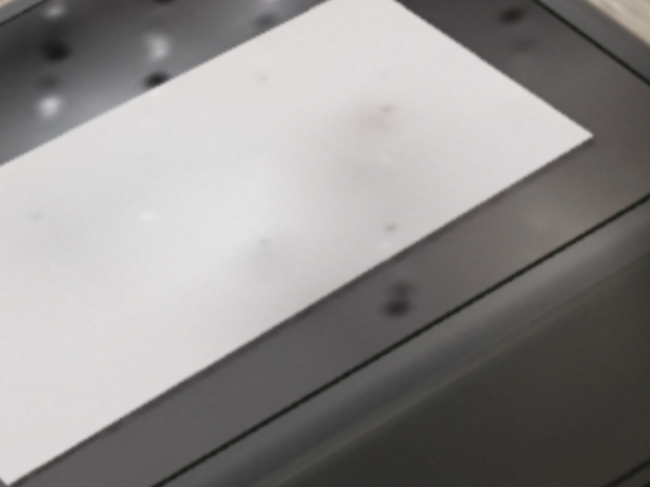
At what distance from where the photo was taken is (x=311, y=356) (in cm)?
106.8

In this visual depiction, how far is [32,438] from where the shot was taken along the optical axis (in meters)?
1.06

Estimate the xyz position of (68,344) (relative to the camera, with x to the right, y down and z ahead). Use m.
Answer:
(-0.072, 0.029, 1.088)

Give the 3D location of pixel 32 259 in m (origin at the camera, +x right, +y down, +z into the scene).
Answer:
(-0.085, 0.005, 1.120)

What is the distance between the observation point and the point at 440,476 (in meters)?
1.07

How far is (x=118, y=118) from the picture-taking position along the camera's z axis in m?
1.16

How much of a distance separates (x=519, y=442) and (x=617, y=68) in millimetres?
126

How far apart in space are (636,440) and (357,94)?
136 millimetres

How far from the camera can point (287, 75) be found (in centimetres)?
116.4

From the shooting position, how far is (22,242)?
1127 millimetres

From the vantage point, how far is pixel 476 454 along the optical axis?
1.07m

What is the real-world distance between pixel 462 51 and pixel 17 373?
0.572 feet

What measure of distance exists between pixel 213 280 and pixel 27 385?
0.06 meters

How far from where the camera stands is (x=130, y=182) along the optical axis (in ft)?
3.74
